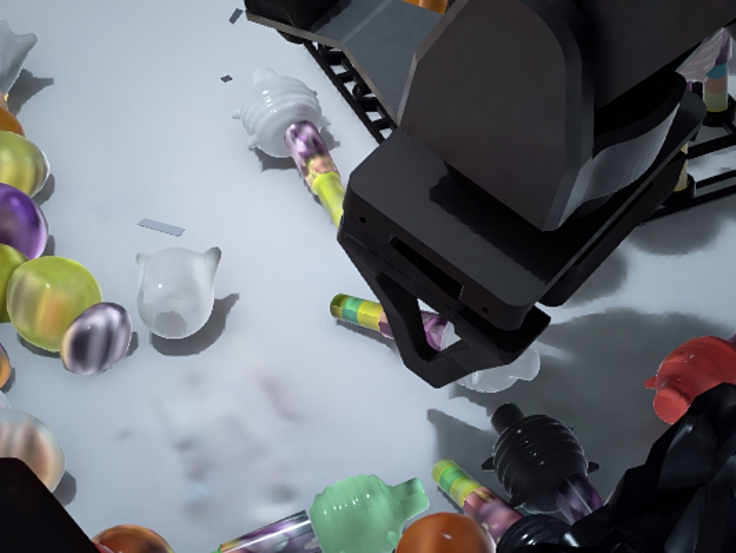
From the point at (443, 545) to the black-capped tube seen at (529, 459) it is 1.7 in.
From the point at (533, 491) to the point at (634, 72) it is 6.6 in.
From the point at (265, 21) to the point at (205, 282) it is 4.9 in.
